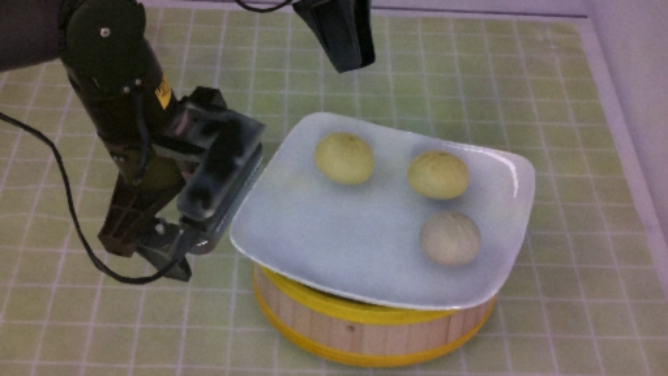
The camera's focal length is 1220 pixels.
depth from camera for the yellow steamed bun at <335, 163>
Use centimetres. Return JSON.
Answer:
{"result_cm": 107}
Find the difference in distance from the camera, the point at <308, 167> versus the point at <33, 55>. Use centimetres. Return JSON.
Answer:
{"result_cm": 40}
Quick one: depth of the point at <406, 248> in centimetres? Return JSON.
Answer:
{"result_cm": 103}
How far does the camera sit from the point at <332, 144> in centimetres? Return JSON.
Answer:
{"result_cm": 108}
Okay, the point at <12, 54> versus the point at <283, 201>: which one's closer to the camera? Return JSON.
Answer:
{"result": "point at <12, 54>"}
